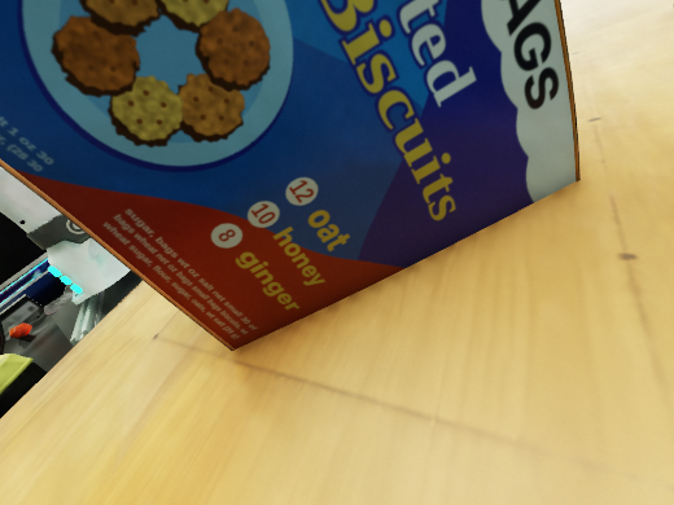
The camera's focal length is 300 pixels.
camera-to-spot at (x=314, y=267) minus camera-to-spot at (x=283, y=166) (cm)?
3.7 centimeters

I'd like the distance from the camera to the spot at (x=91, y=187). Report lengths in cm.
11.8 centimeters

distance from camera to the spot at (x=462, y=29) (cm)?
12.8 centimeters

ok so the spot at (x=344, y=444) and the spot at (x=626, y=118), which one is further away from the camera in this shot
The spot at (x=626, y=118)

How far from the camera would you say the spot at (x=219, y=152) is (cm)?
12.4 centimeters

